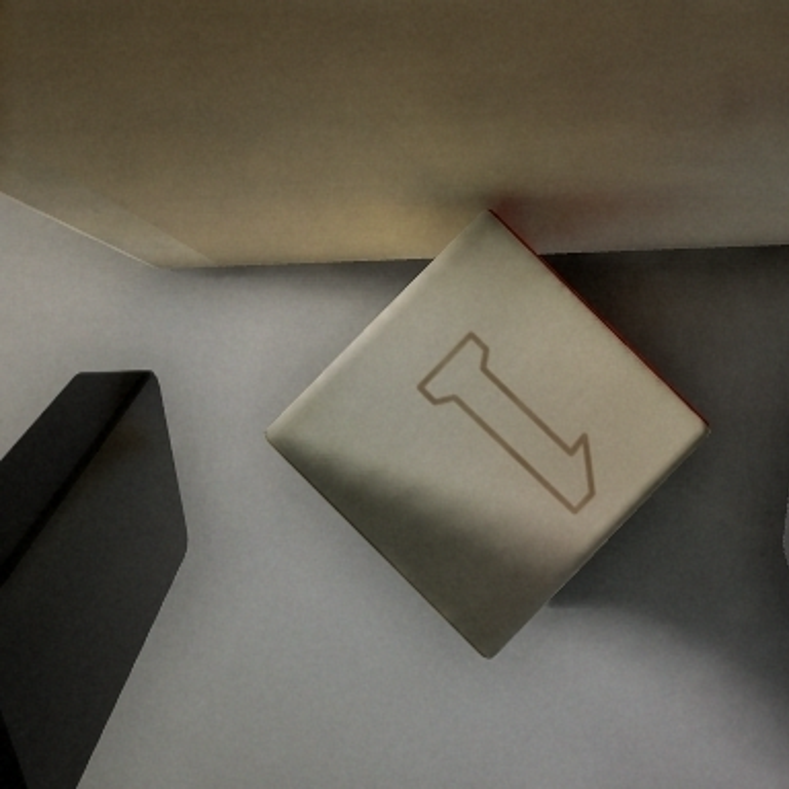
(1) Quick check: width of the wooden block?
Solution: Around 3.0 cm across.
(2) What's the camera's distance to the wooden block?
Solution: Roughly 9.1 cm.
